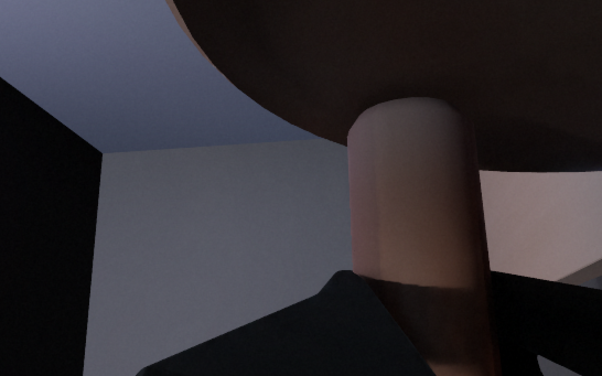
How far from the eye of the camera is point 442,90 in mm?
108

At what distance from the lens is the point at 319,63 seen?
3.83 inches

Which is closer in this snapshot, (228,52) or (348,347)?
(348,347)

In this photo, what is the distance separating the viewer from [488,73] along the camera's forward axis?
101mm

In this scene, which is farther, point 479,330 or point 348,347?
point 479,330

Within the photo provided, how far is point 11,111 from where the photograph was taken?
5.636ft

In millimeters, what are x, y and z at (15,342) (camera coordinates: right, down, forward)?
(-800, 433, 1699)

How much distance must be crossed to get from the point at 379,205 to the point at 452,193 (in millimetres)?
12

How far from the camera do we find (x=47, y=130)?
6.249 feet

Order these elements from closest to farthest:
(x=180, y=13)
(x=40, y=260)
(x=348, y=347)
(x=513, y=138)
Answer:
(x=348, y=347), (x=180, y=13), (x=513, y=138), (x=40, y=260)

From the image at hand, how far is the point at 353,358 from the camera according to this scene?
41 mm

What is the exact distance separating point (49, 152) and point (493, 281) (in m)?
1.990

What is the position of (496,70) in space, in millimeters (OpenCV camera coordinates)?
(32, -19, 100)

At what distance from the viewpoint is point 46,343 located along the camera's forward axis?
6.076 feet

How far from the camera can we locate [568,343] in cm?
7.9

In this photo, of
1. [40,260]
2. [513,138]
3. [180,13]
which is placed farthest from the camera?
[40,260]

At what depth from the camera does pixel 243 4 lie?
0.081 metres

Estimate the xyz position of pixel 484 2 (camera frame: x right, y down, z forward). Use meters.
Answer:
(0.024, -0.025, 0.081)

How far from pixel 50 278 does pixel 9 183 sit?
0.352 m

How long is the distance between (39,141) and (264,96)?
6.322 feet

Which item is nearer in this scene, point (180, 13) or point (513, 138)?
point (180, 13)

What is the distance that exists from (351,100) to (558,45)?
0.036 meters

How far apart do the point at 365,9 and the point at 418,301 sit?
4.3cm
